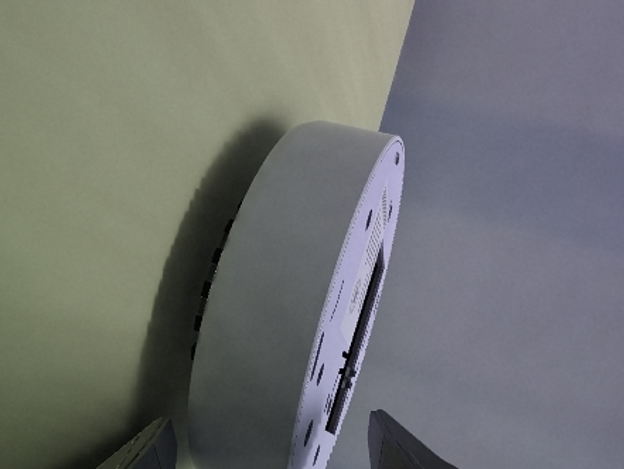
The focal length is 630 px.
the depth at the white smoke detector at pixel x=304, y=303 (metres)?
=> 0.124
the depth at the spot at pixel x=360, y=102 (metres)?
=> 0.284
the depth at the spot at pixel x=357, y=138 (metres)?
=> 0.151
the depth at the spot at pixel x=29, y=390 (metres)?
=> 0.096
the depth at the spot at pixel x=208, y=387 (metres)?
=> 0.130
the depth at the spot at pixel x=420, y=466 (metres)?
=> 0.103
